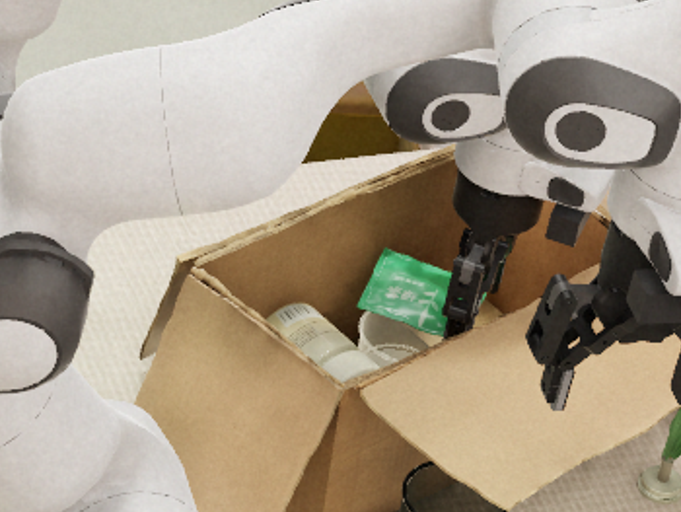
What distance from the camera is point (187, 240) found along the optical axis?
423.9 cm

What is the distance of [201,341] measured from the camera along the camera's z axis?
12.928 ft

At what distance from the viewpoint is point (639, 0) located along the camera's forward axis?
10.264ft

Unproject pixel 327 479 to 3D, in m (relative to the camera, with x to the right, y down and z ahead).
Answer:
(-0.010, 0.181, 3.909)

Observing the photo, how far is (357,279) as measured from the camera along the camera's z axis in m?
4.12

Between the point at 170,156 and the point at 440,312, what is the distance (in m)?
1.02

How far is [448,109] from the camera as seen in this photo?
3833 mm

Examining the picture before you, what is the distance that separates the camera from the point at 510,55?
3.06 metres

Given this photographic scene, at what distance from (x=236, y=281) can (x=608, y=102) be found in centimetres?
101.2

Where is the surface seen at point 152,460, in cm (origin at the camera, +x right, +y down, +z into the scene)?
(-13.2, 14.3, 338.2)

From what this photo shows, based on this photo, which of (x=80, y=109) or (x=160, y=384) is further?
(x=160, y=384)

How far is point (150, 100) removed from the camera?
9.992ft

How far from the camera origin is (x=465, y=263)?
395.2 cm

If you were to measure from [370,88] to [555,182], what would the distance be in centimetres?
17.5

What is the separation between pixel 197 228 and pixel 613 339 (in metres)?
1.11

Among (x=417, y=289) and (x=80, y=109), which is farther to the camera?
(x=417, y=289)

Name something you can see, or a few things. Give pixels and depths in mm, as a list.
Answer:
- artificial flower [666,489]: 4063 mm
- green packet [425,296]: 4059 mm
